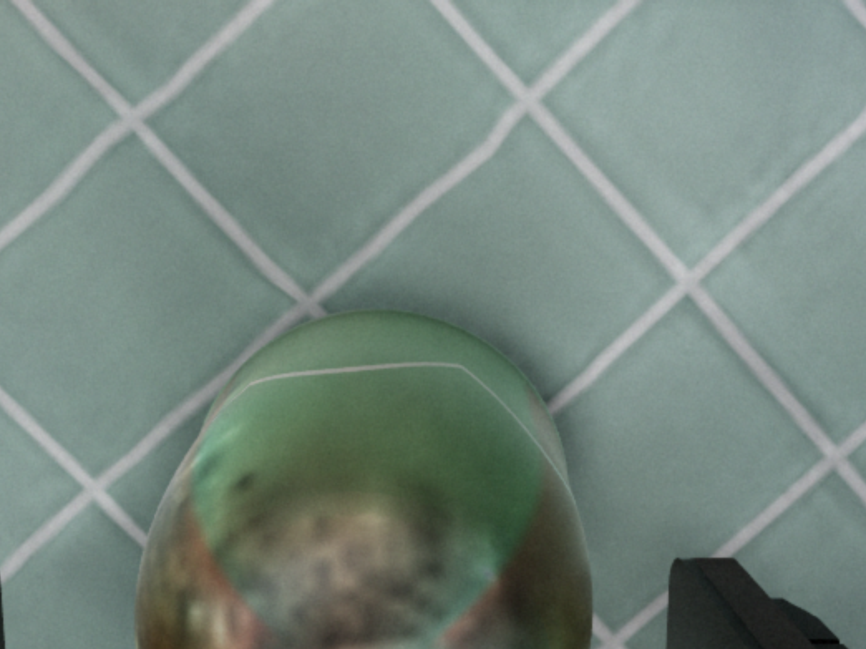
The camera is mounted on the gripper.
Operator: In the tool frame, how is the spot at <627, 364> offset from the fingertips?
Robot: 4.4 cm to the right, 2.8 cm up and 2.6 cm forward.
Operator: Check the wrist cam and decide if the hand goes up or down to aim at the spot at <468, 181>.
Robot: Up.
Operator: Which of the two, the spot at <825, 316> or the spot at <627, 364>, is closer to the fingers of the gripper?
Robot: The spot at <627, 364>.
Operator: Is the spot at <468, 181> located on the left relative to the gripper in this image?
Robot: No.
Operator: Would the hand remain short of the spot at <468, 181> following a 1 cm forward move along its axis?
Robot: Yes.
